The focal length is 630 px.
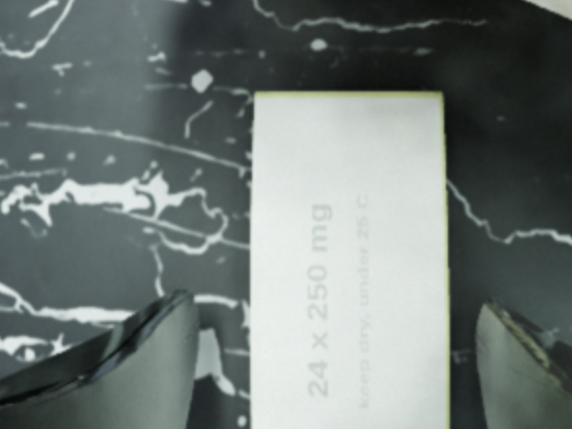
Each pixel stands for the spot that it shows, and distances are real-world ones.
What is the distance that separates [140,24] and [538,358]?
0.152 metres

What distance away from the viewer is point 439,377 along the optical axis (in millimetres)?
143

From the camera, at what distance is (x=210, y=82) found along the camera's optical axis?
18.3 cm

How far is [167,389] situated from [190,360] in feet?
0.059

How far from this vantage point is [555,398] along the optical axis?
0.088 m

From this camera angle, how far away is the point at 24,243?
181 mm

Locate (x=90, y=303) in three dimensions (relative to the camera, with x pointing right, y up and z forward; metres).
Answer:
(-0.057, -0.025, 0.175)

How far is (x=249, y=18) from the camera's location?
0.608 ft

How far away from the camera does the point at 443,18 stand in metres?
0.180

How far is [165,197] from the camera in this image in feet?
0.585

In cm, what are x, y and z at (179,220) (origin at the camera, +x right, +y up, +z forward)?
(-3.0, -0.2, 17.7)

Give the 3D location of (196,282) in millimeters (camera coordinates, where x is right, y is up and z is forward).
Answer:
(-25, -19, 173)

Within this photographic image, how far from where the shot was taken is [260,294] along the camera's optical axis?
151 mm

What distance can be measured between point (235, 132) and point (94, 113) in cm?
4.5

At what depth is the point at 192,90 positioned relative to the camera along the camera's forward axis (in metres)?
0.183
